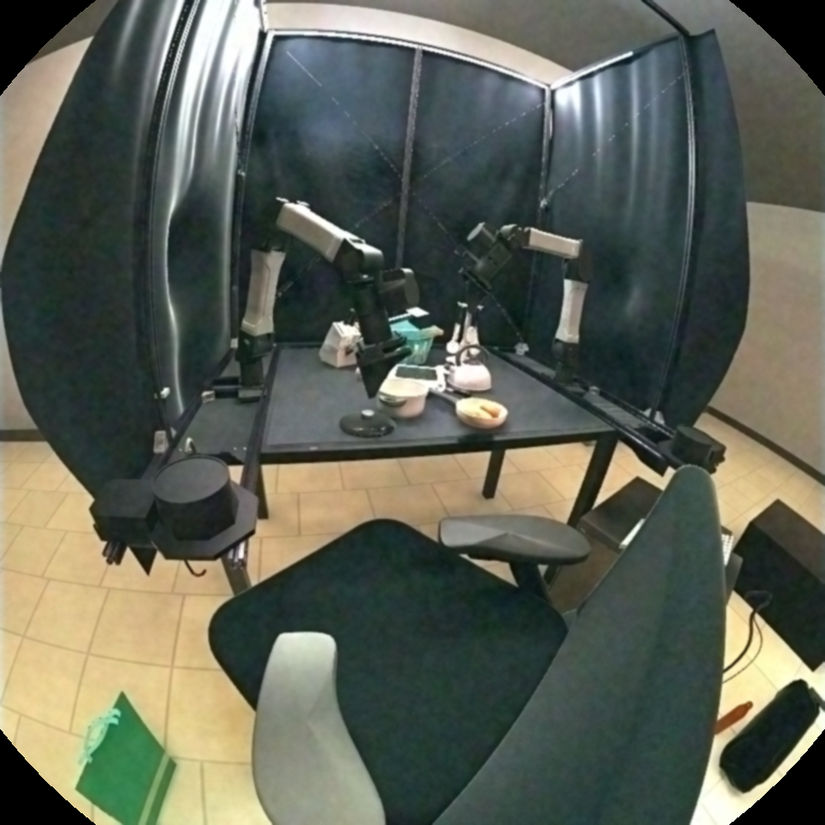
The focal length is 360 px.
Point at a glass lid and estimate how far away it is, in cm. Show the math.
Pixel: (364, 430)
Endpoints: (339, 424), (395, 424)
Apparent span = 395 - 339 = 56 px
True span ≈ 11.2 cm
Depth = focal length * true span / apparent span = 360 * 11.2 / 56 = 72.0 cm
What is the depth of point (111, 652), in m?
0.685
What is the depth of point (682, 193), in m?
0.677
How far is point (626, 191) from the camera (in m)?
0.883
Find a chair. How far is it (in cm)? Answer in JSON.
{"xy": [474, 674], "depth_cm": 44.6}
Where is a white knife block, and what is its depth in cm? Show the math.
Pixel: (336, 334)
Endpoints: (334, 365), (351, 326)
Apparent span = sqrt((351 - 334)^2 + (365 - 326)^2) = 43 px
True span ≈ 13.1 cm
Depth = focal length * true span / apparent span = 360 * 13.1 / 43 = 109.7 cm
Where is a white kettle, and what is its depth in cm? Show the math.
Pixel: (473, 379)
Endpoints: (444, 368), (486, 368)
Apparent span = 486 - 444 = 42 px
True span ≈ 11.8 cm
Depth = focal length * true span / apparent span = 360 * 11.8 / 42 = 101.1 cm
